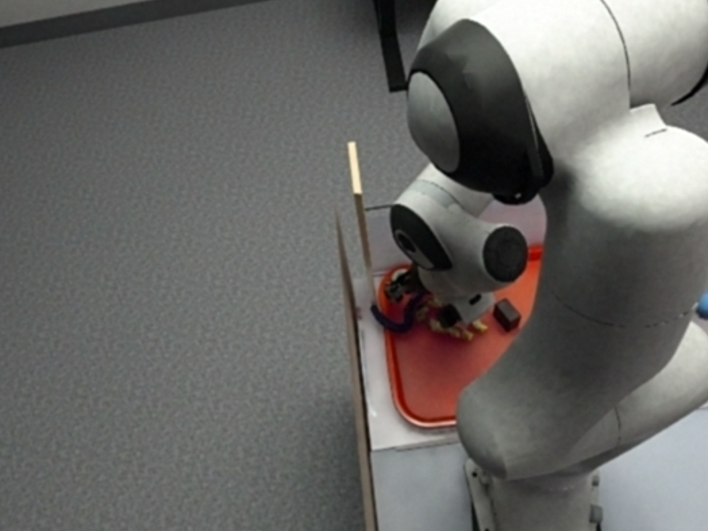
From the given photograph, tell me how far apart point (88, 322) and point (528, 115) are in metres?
1.94

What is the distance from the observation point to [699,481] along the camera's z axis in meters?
0.87

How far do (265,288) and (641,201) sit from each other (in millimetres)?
1696

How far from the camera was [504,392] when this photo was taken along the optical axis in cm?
53.0

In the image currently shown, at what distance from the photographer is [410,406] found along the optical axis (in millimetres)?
958

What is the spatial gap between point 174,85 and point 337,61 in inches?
28.03

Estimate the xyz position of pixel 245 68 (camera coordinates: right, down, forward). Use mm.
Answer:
(-475, -853, 2572)

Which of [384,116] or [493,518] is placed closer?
[493,518]

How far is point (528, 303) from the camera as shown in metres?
1.03

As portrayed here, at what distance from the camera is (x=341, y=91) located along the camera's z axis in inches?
95.85

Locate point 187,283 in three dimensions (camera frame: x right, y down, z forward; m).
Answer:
(-0.583, 0.062, 2.019)

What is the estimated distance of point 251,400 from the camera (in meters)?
1.77

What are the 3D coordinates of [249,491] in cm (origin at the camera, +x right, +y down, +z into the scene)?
(-29.8, 64.0, 163.0)

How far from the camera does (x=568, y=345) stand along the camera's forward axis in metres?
0.45

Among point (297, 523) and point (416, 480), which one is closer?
point (416, 480)

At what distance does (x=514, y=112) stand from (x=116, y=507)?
66.90 inches

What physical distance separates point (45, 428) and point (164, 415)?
0.39 m

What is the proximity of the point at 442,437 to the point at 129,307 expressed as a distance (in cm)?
140.6

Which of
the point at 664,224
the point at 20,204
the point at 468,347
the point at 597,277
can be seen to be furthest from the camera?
the point at 20,204

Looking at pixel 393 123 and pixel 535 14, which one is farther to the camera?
pixel 393 123

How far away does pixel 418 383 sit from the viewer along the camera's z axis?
3.206 feet

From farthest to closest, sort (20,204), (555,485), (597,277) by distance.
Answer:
(20,204), (555,485), (597,277)

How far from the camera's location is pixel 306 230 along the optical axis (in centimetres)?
208.7
